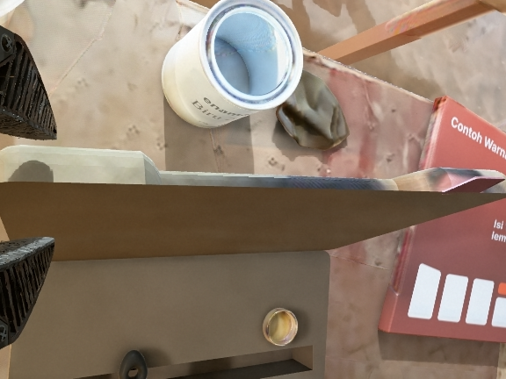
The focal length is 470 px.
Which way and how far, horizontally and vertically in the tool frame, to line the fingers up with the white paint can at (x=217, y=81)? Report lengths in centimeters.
4.4 cm right / 10.0 cm up
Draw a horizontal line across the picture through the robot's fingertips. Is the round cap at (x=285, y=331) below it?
yep
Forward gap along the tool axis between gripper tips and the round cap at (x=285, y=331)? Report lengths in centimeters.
32.5 cm
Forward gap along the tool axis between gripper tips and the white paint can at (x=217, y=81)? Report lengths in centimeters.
24.1 cm
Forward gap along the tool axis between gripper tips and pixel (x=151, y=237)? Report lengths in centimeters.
15.2 cm
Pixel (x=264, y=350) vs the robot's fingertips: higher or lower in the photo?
lower
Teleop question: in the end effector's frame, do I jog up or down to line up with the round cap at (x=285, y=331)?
down
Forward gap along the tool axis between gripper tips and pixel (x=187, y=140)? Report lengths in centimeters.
34.5 cm
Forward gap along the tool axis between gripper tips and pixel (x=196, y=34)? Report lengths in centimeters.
24.2 cm
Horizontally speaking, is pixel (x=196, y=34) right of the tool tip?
yep
